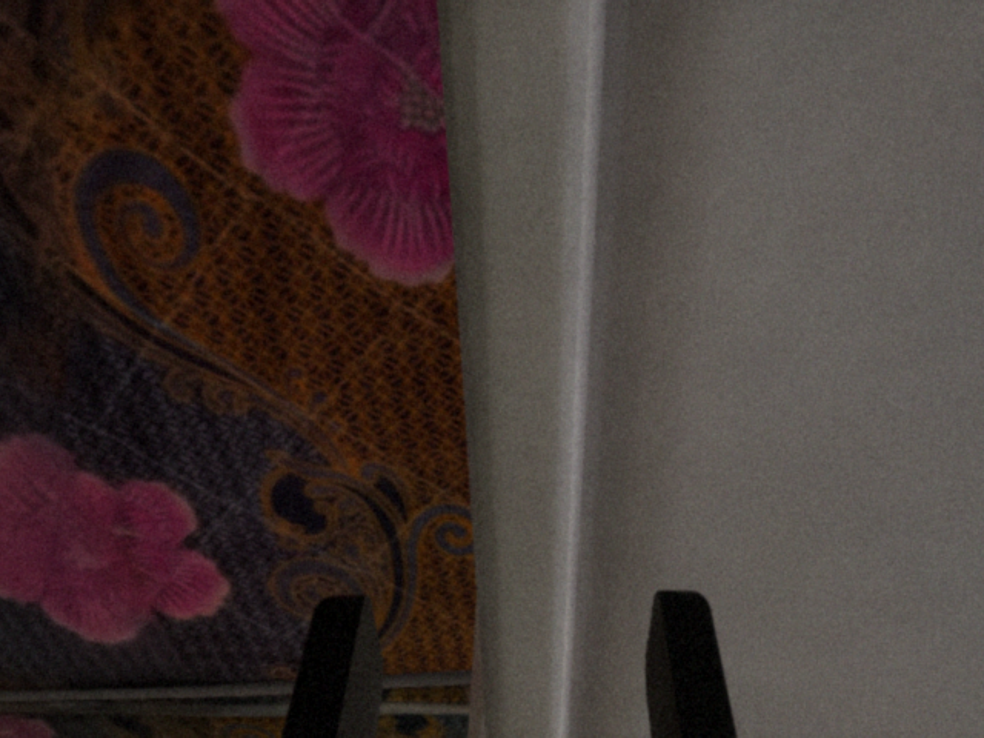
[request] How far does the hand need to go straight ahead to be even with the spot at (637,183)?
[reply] 36 mm.
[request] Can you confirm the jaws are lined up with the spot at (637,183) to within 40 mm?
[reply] No.
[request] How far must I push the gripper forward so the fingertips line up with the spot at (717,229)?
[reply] 36 mm.
